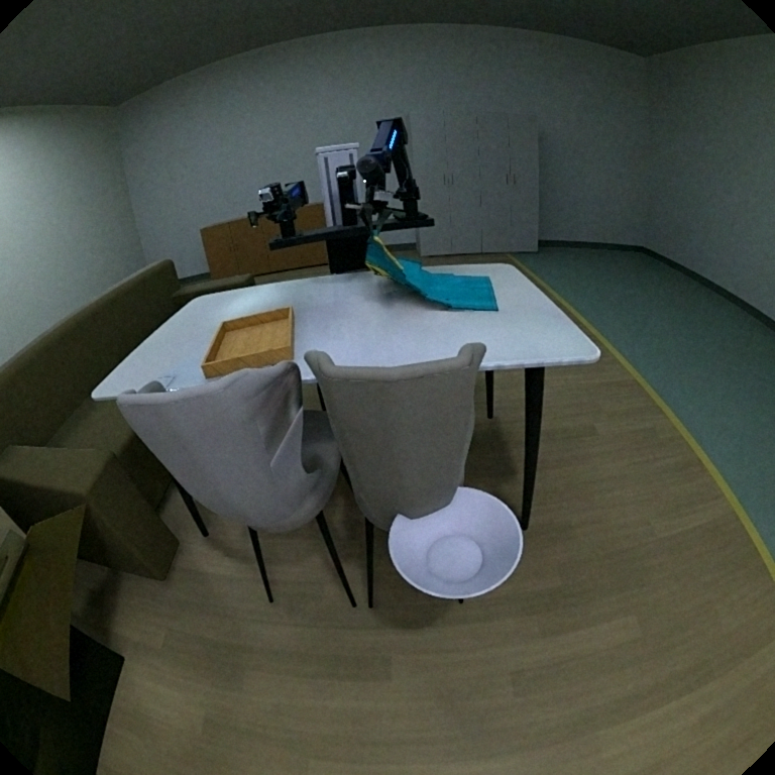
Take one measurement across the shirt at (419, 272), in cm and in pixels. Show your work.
Physical span ~ 41.4 cm
Edges: (366, 250), (497, 304)
Apparent span = sqrt((497 - 366)**2 + (304 - 250)**2) = 142 px
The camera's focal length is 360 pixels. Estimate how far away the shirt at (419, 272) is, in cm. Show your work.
Distance = focal length * physical span / apparent span = 360 * 41.4 / 142 = 105.0 cm
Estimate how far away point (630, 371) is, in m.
1.943
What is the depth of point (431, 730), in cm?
66.1
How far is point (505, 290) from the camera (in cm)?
111.5
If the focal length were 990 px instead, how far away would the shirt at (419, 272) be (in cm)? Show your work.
Distance = focal length * physical span / apparent span = 990 * 41.4 / 142 = 288.6 cm
